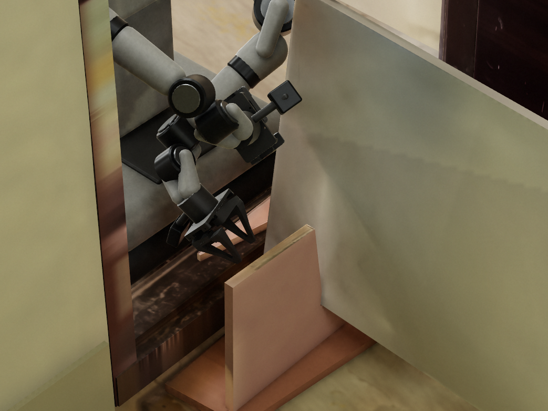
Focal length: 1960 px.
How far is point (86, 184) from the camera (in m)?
3.103
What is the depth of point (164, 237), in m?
3.635
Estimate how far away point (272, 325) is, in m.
3.378
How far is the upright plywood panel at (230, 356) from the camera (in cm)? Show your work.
Physical span ≈ 31.1 cm
Edges: (173, 395), (320, 297)
Span in pixels = √((320 - 173)² + (395 - 297)²) = 177 px
Depth = focal length · physical span / span in pixels = 1960 · 31.1 / 177 = 344.4 cm
